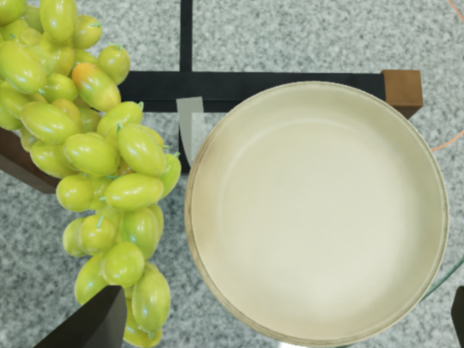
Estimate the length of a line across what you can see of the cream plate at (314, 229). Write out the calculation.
True span ≈ 19.1 cm
Opposite edges: (183, 214), (449, 214)
Apparent span = 449 - 183 = 266 px
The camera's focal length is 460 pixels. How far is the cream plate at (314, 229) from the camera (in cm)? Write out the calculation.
Distance from the camera = focal length * true span / apparent span = 460 * 19.1 / 266 = 33.0 cm
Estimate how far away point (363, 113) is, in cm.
36.4
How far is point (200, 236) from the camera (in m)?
0.330
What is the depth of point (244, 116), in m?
0.348
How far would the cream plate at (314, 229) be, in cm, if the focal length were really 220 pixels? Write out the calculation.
Distance from the camera = focal length * true span / apparent span = 220 * 19.1 / 266 = 15.8 cm
